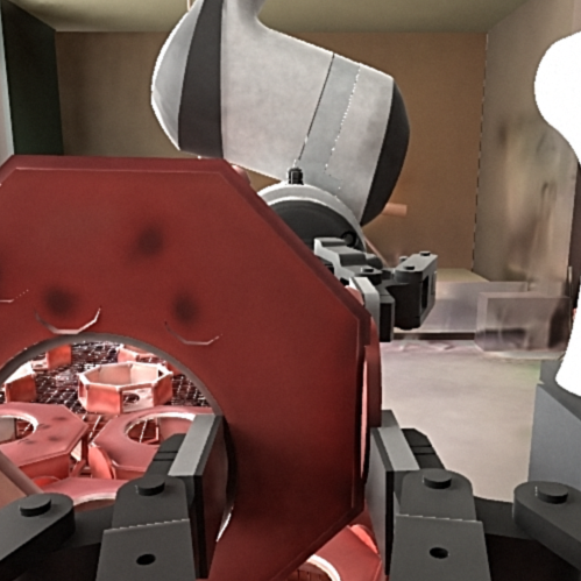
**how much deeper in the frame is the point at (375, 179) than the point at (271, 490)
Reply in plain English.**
Depth difference is 28.7 centimeters.

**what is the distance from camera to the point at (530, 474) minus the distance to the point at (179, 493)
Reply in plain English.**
Around 67.2 centimeters deeper.

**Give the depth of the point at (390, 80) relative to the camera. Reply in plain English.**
The camera is 43.5 centimeters from the point at (390, 80).

